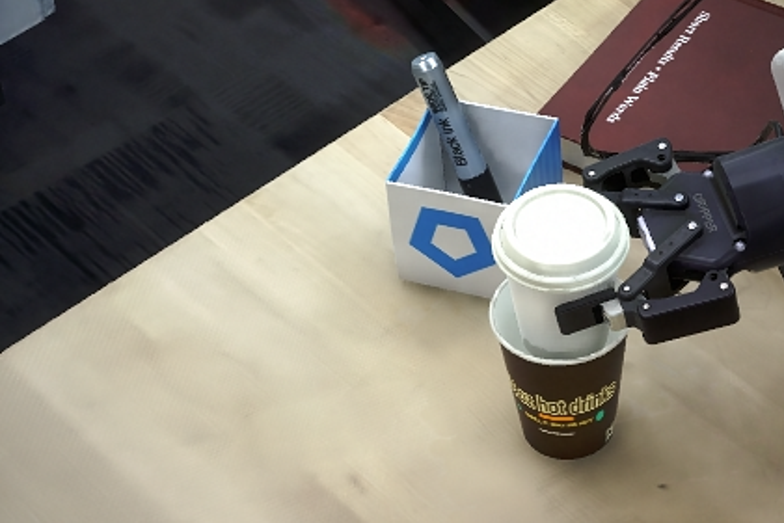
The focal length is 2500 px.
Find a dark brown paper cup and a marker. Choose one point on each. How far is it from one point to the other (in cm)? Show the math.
Dark brown paper cup: at (567, 412), depth ≈ 155.8 cm
Marker: at (453, 116), depth ≈ 169.6 cm
Gap in the image plane ≈ 20.4 cm
Depth gap = 169.6 - 155.8 = 13.8 cm
Distance = √(gap in the image plane² + depth gap²) = √(20.4² + 13.8²) = 24.6 cm
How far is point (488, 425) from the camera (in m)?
1.624
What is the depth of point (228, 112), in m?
3.168
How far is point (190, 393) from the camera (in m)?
1.661
